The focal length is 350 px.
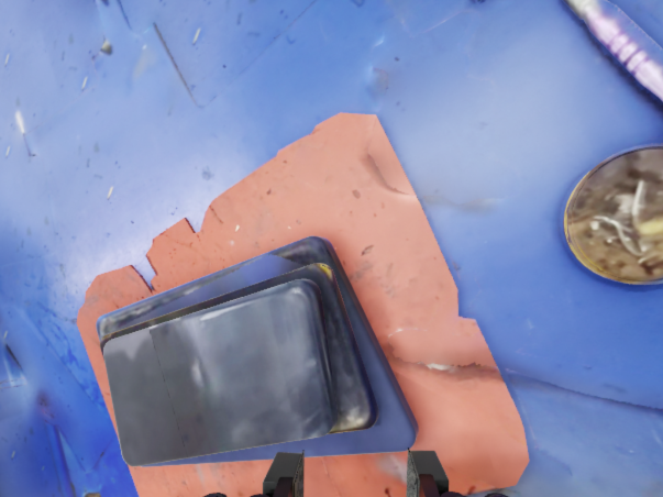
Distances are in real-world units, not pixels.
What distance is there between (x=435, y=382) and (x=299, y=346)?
0.222 feet

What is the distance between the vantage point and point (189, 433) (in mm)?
177

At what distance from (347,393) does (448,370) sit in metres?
0.049

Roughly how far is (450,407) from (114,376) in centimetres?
18.4

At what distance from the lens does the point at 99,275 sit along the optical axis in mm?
256

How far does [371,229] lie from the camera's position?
0.584 ft

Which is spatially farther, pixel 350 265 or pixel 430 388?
pixel 350 265

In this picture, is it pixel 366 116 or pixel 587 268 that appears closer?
pixel 587 268

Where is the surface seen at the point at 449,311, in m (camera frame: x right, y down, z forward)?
(0.056, 0.032, 0.160)

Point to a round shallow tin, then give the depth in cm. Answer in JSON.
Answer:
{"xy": [632, 238], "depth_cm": 12.9}

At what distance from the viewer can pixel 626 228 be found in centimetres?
13.1

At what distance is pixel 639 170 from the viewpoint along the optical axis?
0.429 feet

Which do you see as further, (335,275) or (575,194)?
(335,275)

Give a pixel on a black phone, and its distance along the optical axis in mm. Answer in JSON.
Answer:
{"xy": [212, 387], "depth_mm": 173}

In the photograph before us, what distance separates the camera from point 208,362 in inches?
6.87

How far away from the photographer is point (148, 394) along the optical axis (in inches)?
7.47

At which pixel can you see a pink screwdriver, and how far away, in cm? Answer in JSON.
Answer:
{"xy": [662, 80], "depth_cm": 12.9}

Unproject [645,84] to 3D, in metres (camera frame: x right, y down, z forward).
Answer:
(0.119, -0.059, 0.134)

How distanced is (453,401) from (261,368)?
0.303ft

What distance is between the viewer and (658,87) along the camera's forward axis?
0.131 meters
